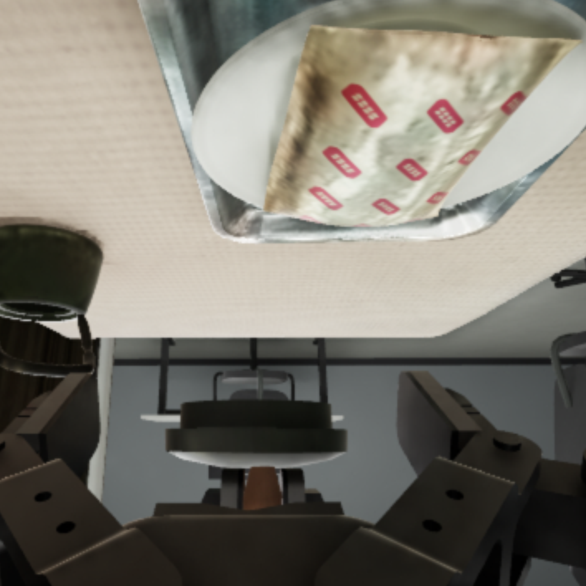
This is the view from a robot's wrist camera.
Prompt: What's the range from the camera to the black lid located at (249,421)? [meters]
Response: Approximately 0.154m.

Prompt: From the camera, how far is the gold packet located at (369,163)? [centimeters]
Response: Approximately 23.5cm.

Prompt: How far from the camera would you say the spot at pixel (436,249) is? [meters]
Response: Approximately 0.464m.

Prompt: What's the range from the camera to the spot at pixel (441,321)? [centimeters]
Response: Approximately 75.4cm.

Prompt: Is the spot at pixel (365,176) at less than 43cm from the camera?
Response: Yes.

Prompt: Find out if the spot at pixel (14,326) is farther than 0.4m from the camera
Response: Yes.

